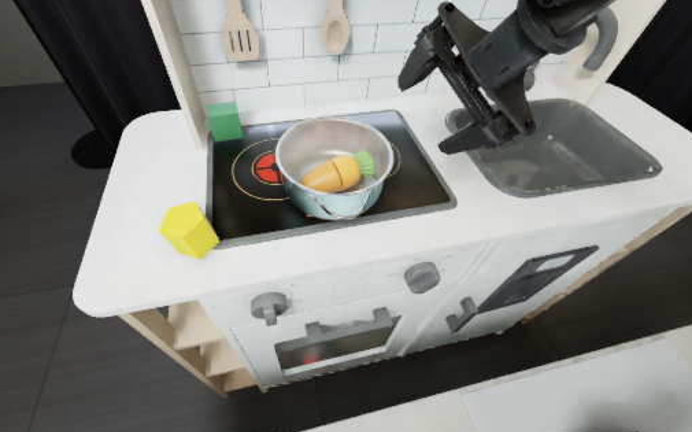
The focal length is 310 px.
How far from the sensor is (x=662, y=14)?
1228 millimetres

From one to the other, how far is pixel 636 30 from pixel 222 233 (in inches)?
23.27

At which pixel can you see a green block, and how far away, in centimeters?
(230, 126), 38.3 centimeters

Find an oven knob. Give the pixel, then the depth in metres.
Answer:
(429,279), 0.368 metres

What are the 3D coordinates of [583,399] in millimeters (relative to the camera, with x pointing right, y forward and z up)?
(251, 368, -194)

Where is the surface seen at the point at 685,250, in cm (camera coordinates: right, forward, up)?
(106.9, 107.9, -10.1)

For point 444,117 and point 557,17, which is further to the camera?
point 444,117

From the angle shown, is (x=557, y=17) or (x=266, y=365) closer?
(x=557, y=17)

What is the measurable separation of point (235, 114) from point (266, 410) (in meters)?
0.641

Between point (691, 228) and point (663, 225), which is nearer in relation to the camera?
point (663, 225)

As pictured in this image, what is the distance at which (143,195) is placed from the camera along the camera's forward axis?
33.5 centimetres

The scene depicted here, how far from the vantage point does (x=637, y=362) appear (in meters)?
0.398

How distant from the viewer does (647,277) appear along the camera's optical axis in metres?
1.003

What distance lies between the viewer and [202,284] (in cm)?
28.0

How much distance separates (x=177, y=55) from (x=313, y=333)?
37.5 centimetres

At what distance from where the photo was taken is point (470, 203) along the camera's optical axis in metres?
0.368

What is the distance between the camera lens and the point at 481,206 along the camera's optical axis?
14.45 inches

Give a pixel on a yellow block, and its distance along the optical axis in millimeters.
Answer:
(193, 232), 268 millimeters

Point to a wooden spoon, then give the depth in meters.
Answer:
(333, 36), 0.375 meters

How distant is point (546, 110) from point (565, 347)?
64.2cm

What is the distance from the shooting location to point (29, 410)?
65.3 centimetres
